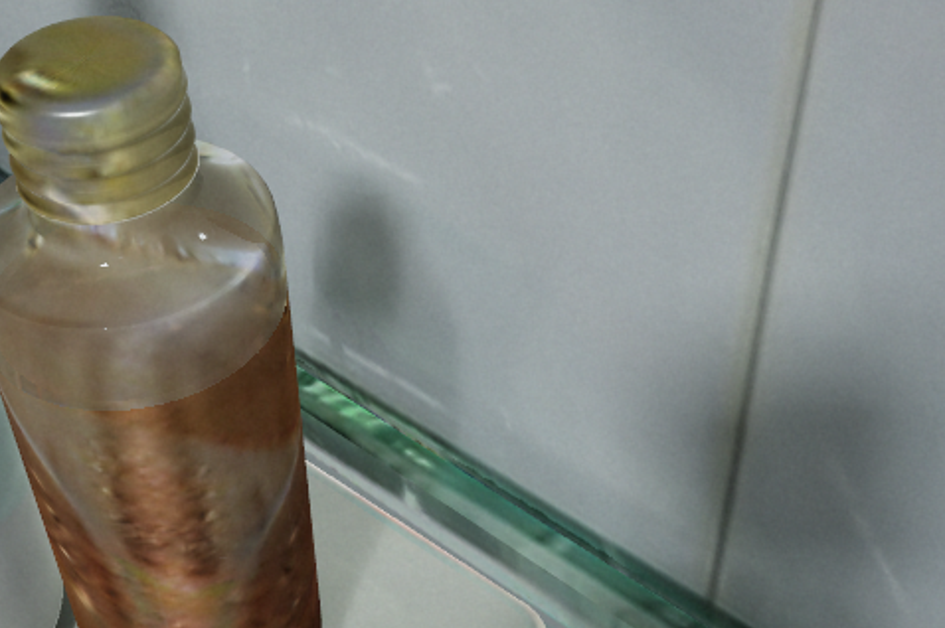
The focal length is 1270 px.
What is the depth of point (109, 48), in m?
0.173
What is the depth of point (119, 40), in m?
0.175
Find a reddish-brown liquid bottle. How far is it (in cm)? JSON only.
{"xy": [212, 615], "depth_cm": 22.2}
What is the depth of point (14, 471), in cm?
24.0
